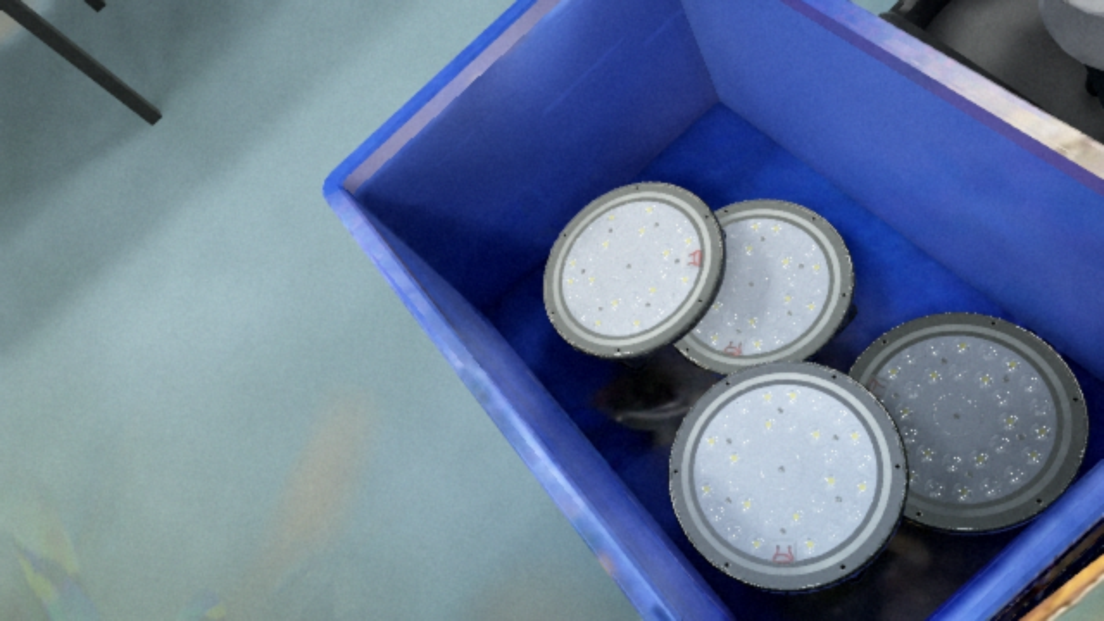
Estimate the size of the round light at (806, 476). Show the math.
Real span: about 20.2 cm
Edges: (668, 476), (910, 476)
Apparent span = 910 - 668 = 242 px
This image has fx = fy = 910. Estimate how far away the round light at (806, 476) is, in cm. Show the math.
Distance = focal length * real span / apparent span = 910 * 20.2 / 242 = 76.0 cm
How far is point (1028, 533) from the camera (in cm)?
51.1
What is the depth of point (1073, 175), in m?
0.602
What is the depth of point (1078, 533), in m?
0.504
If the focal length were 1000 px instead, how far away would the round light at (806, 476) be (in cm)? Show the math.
Distance = focal length * real span / apparent span = 1000 * 20.2 / 242 = 83.5 cm
